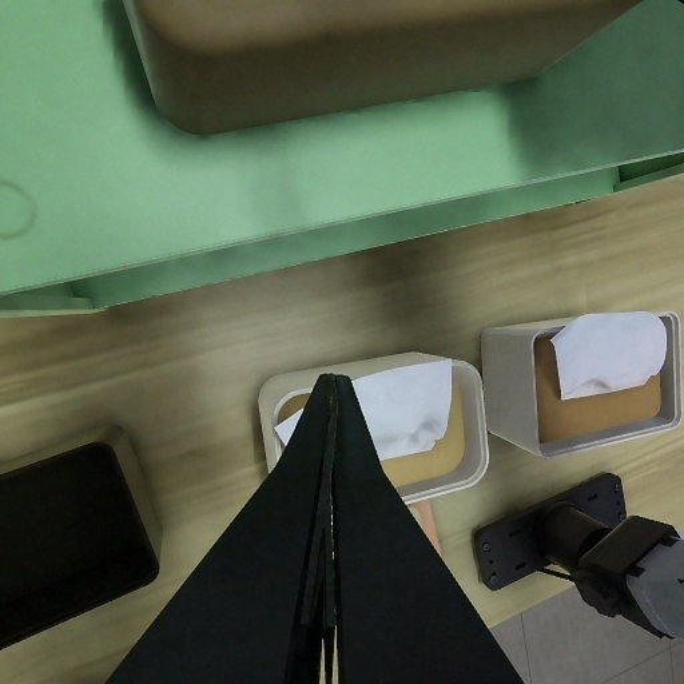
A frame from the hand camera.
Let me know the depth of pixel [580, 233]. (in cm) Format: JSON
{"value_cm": 51.9}
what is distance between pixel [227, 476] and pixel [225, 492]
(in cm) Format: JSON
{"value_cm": 1.5}
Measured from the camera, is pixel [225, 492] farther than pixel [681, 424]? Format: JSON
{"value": false}
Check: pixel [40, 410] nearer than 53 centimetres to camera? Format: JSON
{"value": true}
